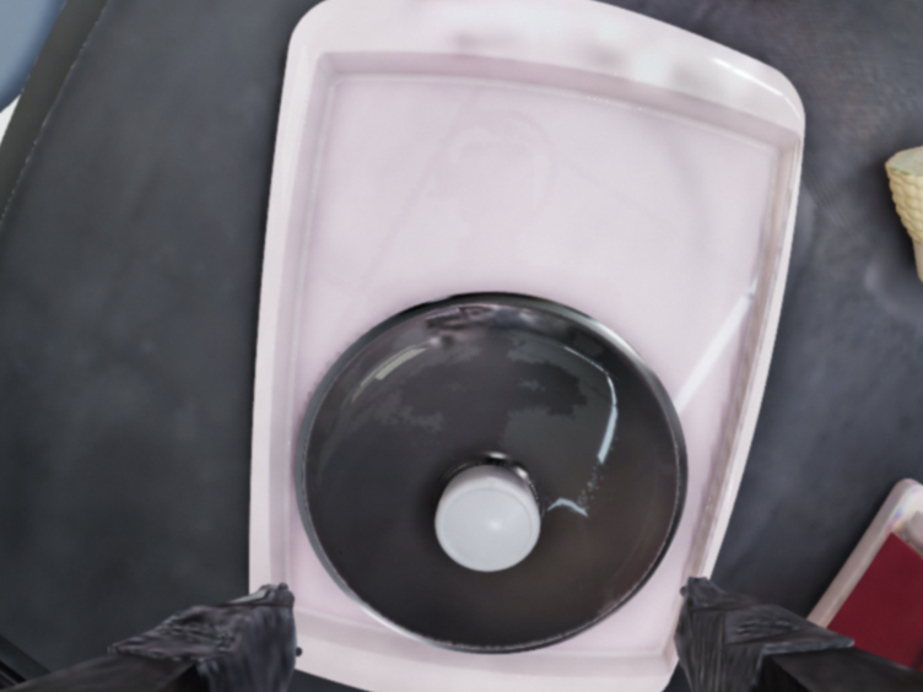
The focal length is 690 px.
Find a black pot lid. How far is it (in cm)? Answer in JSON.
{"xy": [476, 437], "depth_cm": 19.1}
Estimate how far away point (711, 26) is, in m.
0.182
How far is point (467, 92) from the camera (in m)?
0.184
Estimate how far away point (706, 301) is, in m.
0.198
